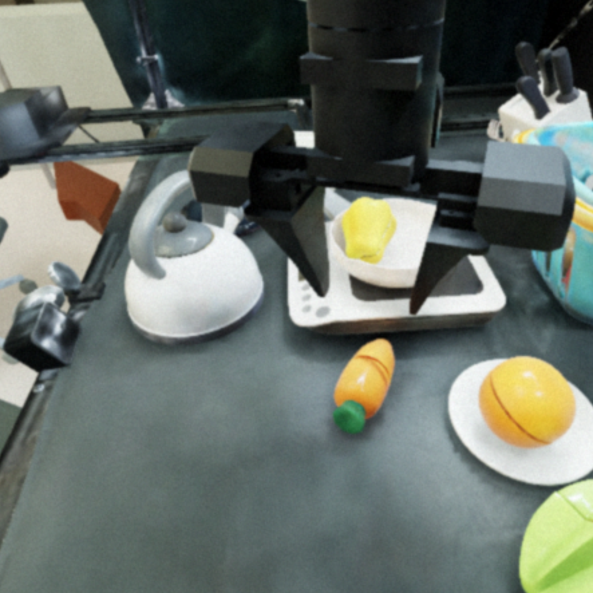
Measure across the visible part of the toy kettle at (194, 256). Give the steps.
Real span ≈ 10.4 cm
Edge pixels: (125, 275), (243, 243)
Apparent span = √((243 - 125)² + (275 - 243)²) = 122 px
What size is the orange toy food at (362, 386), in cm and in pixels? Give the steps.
Real span ≈ 5.2 cm
Edge pixels: (341, 429), (375, 361)
Apparent span = √((375 - 341)² + (429 - 361)²) = 76 px
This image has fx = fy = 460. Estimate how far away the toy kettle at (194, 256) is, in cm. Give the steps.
Depth = focal length · real span / apparent span = 460 · 10.4 / 122 = 39.2 cm
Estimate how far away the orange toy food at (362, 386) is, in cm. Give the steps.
Depth = focal length · real span / apparent span = 460 · 5.2 / 76 = 31.5 cm
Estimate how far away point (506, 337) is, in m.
0.39
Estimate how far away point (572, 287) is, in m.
0.38
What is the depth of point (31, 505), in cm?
28.6
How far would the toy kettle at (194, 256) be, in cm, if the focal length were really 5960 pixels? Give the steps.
Depth = focal length · real span / apparent span = 5960 · 10.4 / 122 = 508.1 cm
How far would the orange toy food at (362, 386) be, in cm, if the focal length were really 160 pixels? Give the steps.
Depth = focal length · real span / apparent span = 160 · 5.2 / 76 = 10.9 cm
